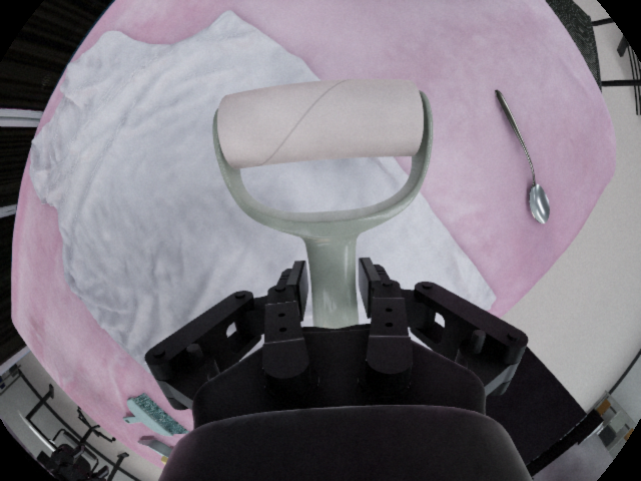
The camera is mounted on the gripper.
### Determine the left-right offset of the metal spoon from the fingertips.
Roughly 0.255m to the right for the metal spoon.

### From the wrist camera's point of view, how high or low is the metal spoon relative to the gripper's aim?
Just 0.034m up.

### The metal spoon: still ahead of the fingertips after they advance 0.06m in the direction they face?
yes

